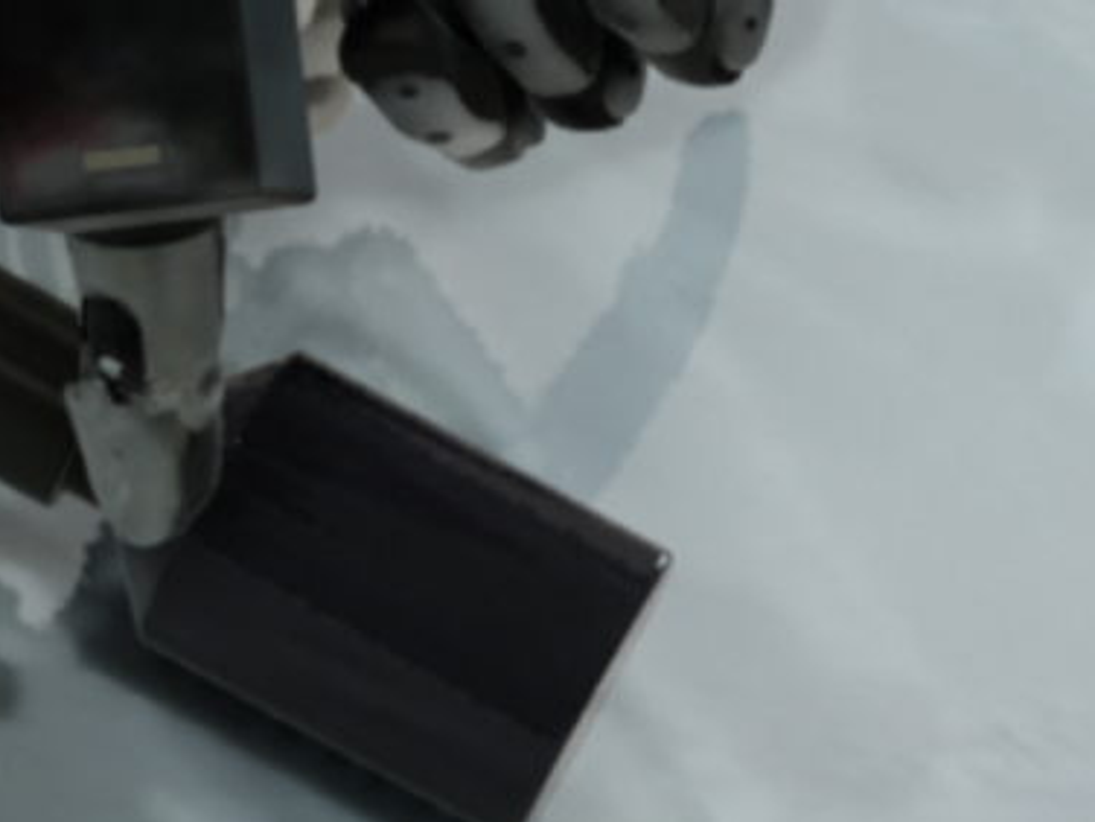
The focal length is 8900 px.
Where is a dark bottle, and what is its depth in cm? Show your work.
Pixel: (377, 645)
Edges: (299, 728), (460, 435)
Apparent size = sqrt((460 - 299)**2 + (728 - 435)**2) = 334 px
Actual size ~ 4.2 cm
Depth = focal length * actual size / apparent size = 8900 * 4.2 / 334 = 111.9 cm
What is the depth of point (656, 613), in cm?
118.0
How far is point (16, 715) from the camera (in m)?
1.099
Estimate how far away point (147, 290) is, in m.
1.051
